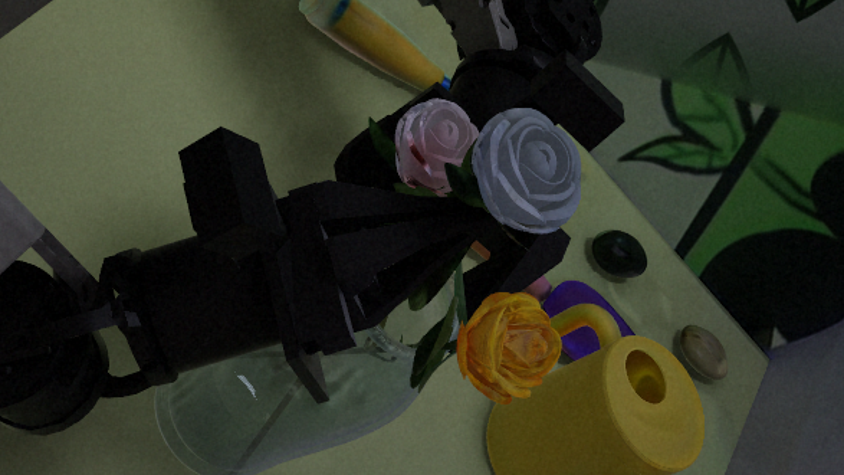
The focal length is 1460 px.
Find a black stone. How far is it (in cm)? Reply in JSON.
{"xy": [614, 246], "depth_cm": 114.4}
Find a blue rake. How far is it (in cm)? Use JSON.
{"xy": [344, 28], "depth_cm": 104.2}
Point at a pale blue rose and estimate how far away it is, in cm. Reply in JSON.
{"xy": [528, 153], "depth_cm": 59.5}
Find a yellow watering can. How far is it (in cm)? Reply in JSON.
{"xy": [614, 410], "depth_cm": 91.9}
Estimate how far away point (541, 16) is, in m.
0.833
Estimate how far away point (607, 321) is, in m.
0.975
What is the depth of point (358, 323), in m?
0.653
